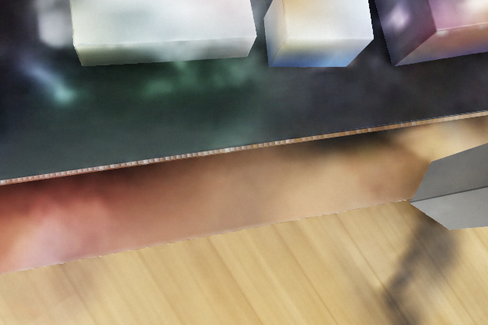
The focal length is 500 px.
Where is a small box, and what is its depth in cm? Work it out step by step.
Position in the image: (318, 21)
Edge pixels: (264, 25), (371, 25)
Size in pixels = 371 - 264 = 107 px
True size ≈ 8.3 cm
Distance = focal length · true size / size in pixels = 500 · 8.3 / 107 = 38.8 cm
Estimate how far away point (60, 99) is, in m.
0.356
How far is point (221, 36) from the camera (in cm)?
34.9
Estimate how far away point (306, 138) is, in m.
0.393
